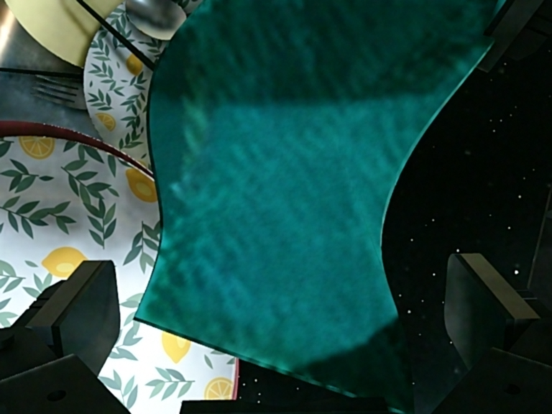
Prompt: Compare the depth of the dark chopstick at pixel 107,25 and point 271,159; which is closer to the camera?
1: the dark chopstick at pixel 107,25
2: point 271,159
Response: 2

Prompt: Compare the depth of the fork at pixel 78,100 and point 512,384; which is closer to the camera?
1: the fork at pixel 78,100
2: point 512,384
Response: 2

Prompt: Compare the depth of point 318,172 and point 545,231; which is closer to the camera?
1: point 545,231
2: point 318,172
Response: 2

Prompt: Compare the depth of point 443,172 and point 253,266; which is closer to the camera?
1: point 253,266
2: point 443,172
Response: 1

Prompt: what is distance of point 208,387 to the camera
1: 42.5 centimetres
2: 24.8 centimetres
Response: 2

